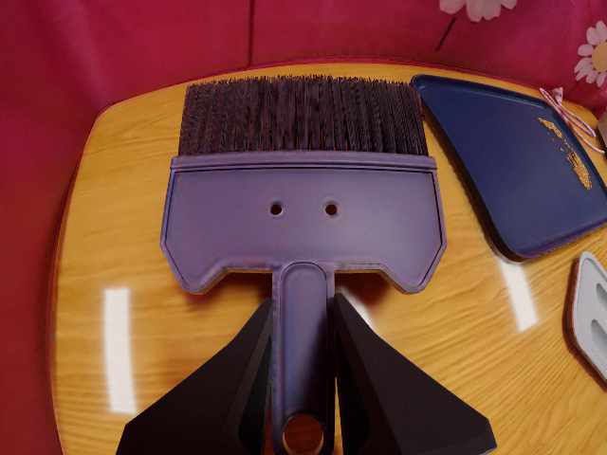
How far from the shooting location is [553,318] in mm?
136

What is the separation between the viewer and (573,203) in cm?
18.6

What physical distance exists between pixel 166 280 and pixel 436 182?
0.17 m

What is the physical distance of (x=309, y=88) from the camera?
0.15 metres

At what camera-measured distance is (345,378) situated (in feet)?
0.27

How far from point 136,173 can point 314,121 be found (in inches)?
5.87

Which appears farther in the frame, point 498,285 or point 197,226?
point 498,285

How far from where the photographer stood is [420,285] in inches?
4.17

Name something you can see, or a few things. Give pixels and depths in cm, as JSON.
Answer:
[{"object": "hand brush", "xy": [376, 204], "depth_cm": 12.2}, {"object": "crumbs", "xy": [583, 180], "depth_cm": 20.1}, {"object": "toaster power cord", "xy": [562, 113], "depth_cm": 27.2}, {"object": "dark blue tray", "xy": [517, 206], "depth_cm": 17.7}]

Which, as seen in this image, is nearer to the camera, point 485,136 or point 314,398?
point 314,398

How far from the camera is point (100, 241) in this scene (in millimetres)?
155

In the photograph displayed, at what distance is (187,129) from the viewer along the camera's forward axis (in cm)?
13.6

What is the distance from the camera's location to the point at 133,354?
12.4cm

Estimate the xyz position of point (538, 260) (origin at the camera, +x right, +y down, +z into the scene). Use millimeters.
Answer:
(196, 27, 159)

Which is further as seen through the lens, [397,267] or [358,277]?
[358,277]

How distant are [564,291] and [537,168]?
0.14 m

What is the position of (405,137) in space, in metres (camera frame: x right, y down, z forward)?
(0.058, -0.051, 0.138)
